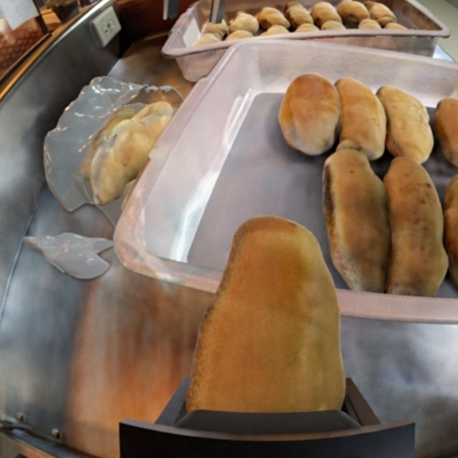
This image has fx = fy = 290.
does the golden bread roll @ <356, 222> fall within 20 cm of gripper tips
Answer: yes
